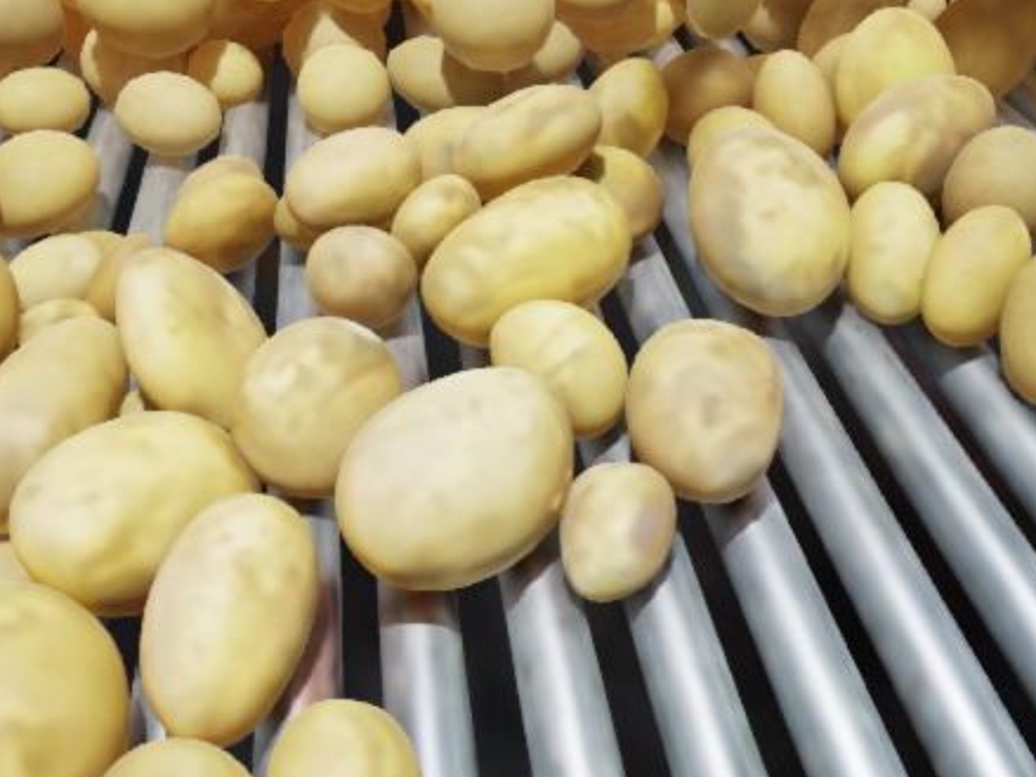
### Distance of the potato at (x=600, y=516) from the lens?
about 24.2 centimeters

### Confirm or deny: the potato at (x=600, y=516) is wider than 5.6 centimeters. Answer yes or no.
no

